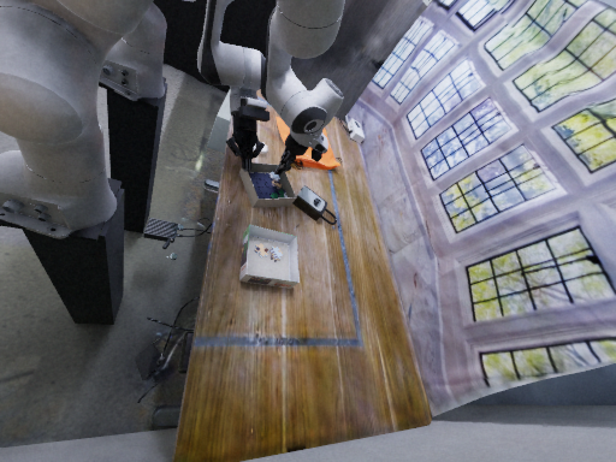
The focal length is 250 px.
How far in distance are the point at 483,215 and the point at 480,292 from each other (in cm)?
23.9

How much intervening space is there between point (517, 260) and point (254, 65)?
0.894 metres

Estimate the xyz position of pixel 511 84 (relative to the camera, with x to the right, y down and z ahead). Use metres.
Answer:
(0.665, -0.477, 0.823)

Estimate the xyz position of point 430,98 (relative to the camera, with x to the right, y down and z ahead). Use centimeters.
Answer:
(52.1, -56.7, 107.7)

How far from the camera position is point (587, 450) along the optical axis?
42.5 centimetres

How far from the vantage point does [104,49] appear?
35.6 centimetres

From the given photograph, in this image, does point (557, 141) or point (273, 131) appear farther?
point (273, 131)

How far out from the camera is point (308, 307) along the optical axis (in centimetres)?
74.9

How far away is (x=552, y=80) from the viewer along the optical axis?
73.9 centimetres

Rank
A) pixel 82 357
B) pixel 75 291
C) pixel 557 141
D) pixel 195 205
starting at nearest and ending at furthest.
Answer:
1. pixel 557 141
2. pixel 75 291
3. pixel 82 357
4. pixel 195 205

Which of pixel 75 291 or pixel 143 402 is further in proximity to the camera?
pixel 143 402

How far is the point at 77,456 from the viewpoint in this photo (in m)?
0.638

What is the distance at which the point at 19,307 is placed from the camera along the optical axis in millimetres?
1044

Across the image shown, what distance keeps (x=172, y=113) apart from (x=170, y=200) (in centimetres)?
84.4

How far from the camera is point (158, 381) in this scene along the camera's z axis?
3.791 feet

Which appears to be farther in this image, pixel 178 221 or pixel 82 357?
pixel 178 221

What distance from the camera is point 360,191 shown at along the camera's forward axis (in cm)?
122.5

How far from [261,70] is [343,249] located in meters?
0.630

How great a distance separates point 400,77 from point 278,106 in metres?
0.991

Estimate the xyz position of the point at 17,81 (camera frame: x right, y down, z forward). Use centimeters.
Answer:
(-29.5, -15.2, 25.6)

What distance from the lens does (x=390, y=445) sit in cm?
54.5

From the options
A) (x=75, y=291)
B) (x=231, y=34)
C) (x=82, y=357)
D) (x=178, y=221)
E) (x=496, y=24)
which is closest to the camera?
(x=75, y=291)

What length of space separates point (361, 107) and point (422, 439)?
1574 mm
